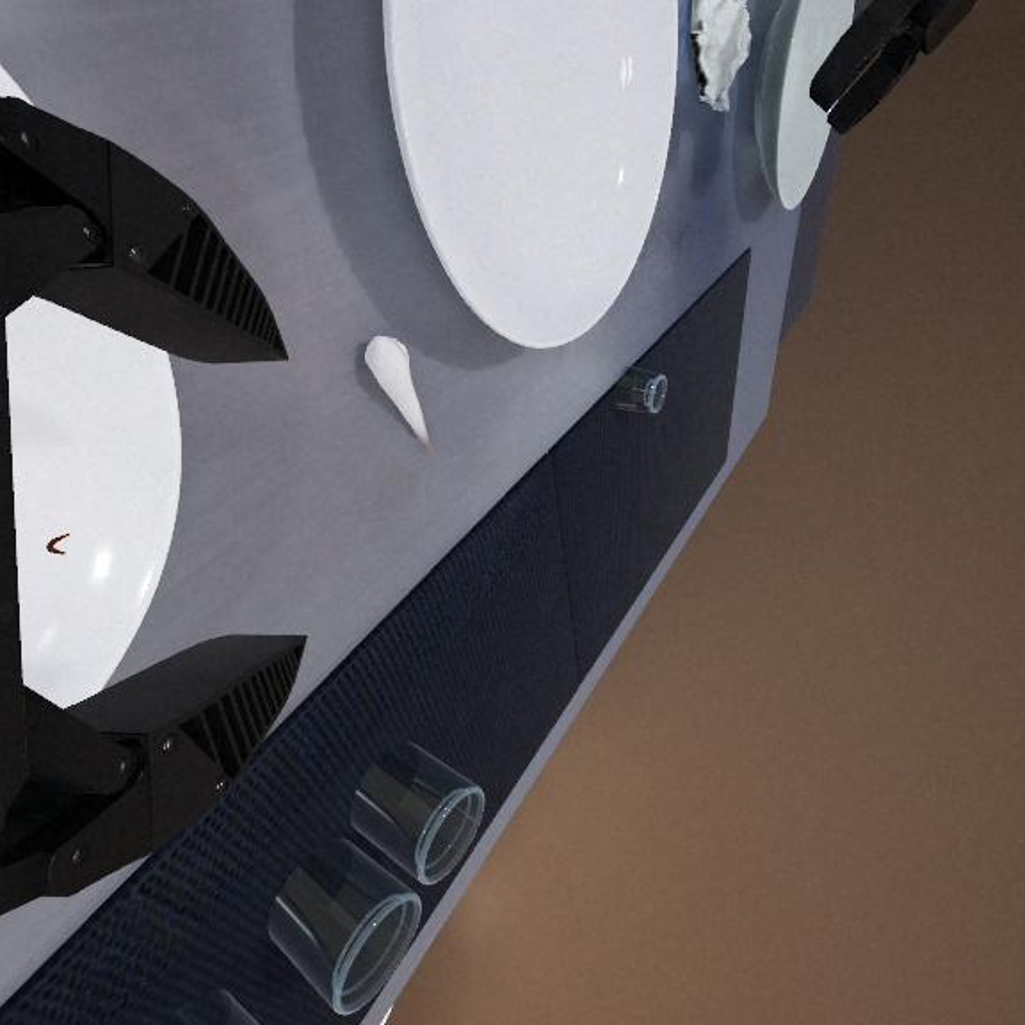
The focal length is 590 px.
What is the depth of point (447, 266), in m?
0.320
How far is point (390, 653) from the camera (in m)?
0.460
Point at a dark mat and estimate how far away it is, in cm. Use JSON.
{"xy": [675, 451], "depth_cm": 90.4}
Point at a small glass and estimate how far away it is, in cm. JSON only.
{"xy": [632, 387], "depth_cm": 65.0}
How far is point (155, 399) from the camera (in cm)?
22.0
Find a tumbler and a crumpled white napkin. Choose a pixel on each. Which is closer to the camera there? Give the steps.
Tumbler: at (362, 919), depth ≈ 40.9 cm
Crumpled white napkin: at (712, 34), depth ≈ 56.3 cm
Comparison: 40.9 < 56.3
Closer: tumbler
